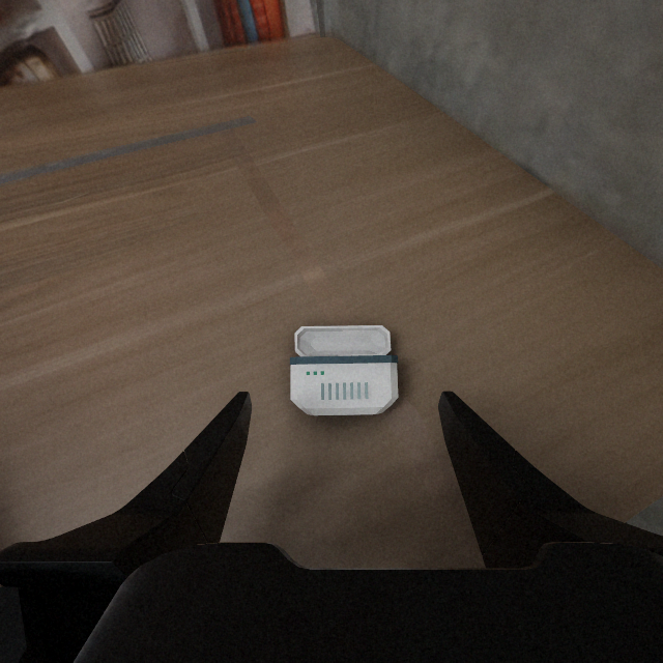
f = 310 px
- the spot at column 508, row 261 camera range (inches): 10
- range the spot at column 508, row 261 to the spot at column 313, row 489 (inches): 9
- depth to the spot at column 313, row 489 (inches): 7
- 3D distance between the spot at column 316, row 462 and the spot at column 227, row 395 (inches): 3
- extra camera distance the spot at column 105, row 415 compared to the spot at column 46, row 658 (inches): 5
